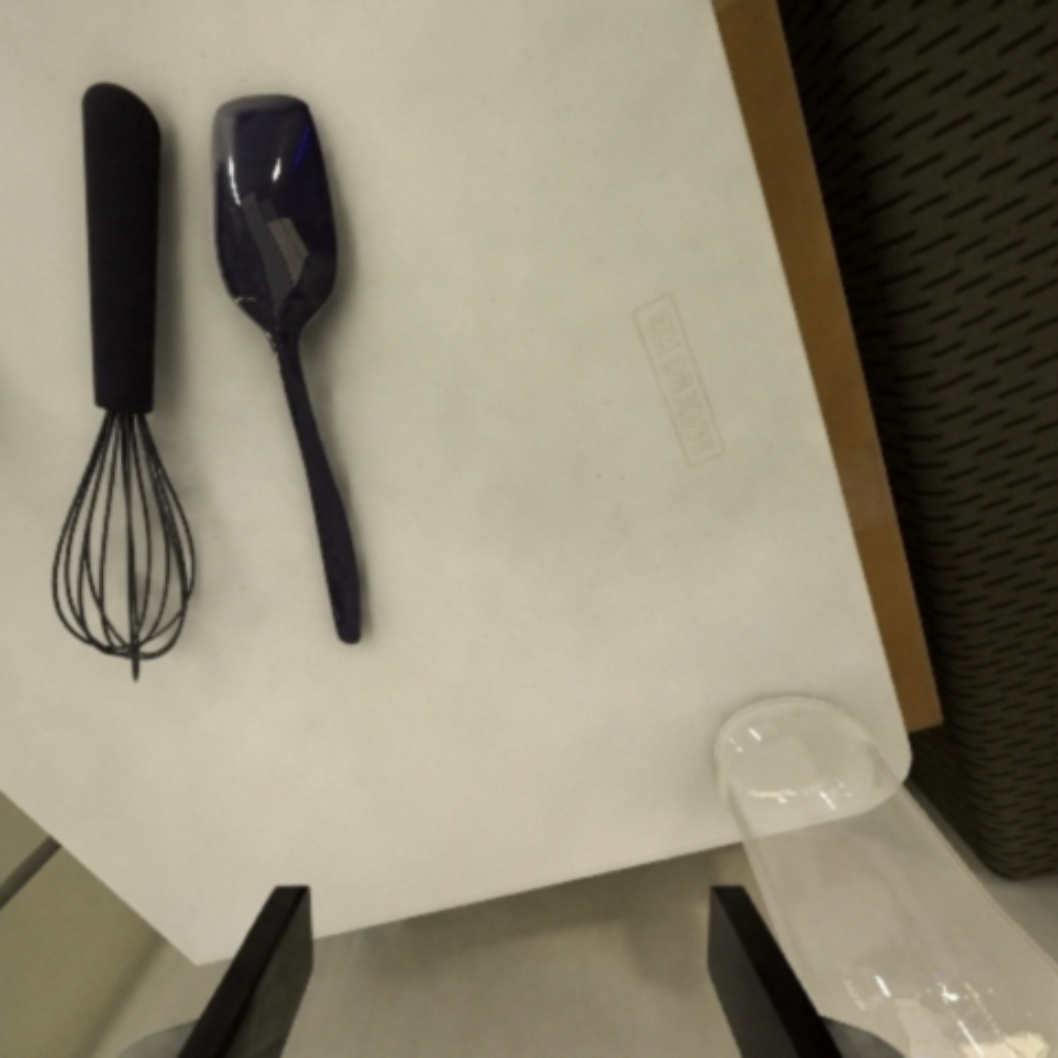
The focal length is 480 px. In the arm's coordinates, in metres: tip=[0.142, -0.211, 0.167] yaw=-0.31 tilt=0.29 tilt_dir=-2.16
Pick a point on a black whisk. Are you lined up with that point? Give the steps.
Black whisk: pixel (117, 157)
Going straight down, the gripper lands at: (534, 580)
Offset right in the picture: about -0.159 m
Offset up in the picture: about 0.185 m
Picture right, in the arm's axes = (cos(yaw), sin(yaw)) = (cos(-0.31), sin(-0.31)) = (0.952, -0.305)
Picture up, in the arm's axes = (-sin(yaw), cos(yaw)) = (0.305, 0.952)
Move = offset right * picture right + offset up * picture up = -0.159 * (0.952, -0.305) + 0.185 * (0.305, 0.952) = (-0.095, 0.225) m
Target = tip + move = (0.142, -0.211) + (-0.095, 0.225) = (0.047, 0.014) m
Length of the move = sqrt((-0.095)^2 + 0.225^2) = 0.244 m
Lined up (within 0.02 m)? 0.244 >= 0.02, so no
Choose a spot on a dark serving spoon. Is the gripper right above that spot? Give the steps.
Dark serving spoon: pixel (256, 272)
Going straight down, the gripper lands at: (534, 580)
Offset right in the picture: about -0.110 m
Offset up in the picture: about 0.145 m
Picture right, in the arm's axes = (cos(yaw), sin(yaw)) = (cos(-0.31), sin(-0.31)) = (0.952, -0.305)
Picture up, in the arm's axes = (-sin(yaw), cos(yaw)) = (0.305, 0.952)
Move = offset right * picture right + offset up * picture up = -0.110 * (0.952, -0.305) + 0.145 * (0.305, 0.952) = (-0.060, 0.172) m
Target = tip + move = (0.142, -0.211) + (-0.060, 0.172) = (0.082, -0.039) m
Length of the move = sqrt((-0.060)^2 + 0.172^2) = 0.182 m
Lined up (within 0.02 m)? 0.182 >= 0.02, so no
